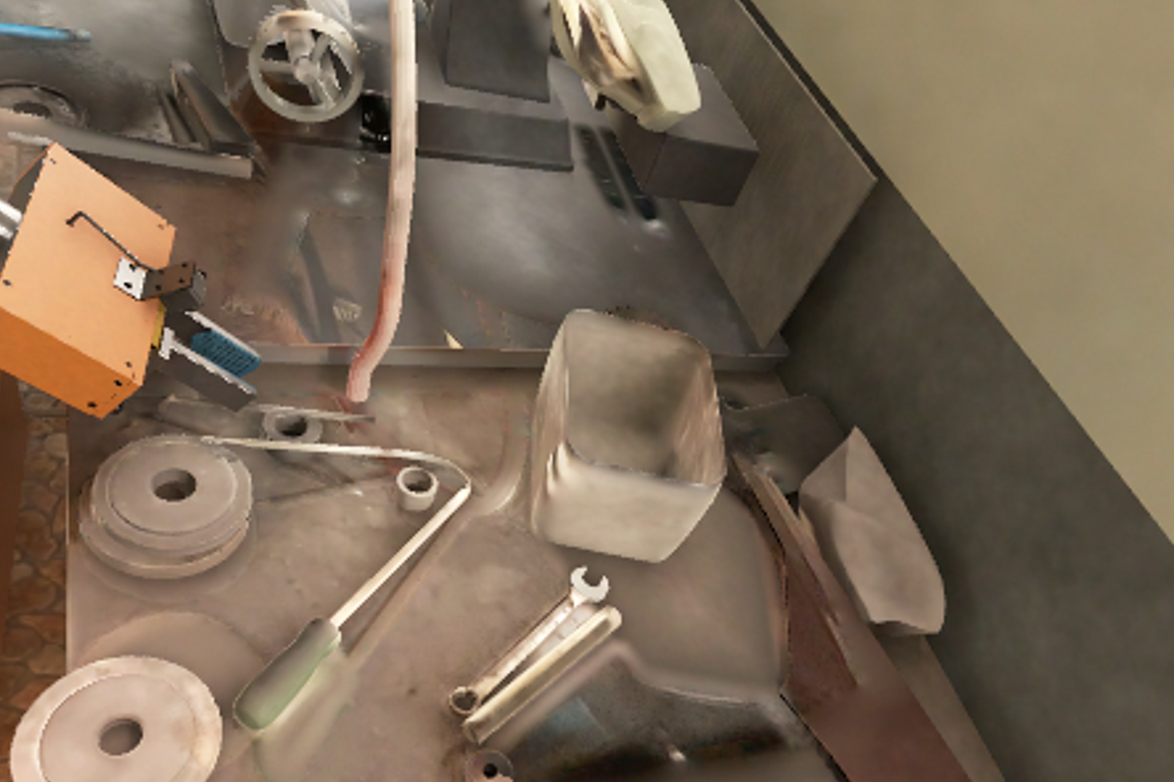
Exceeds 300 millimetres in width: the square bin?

No.

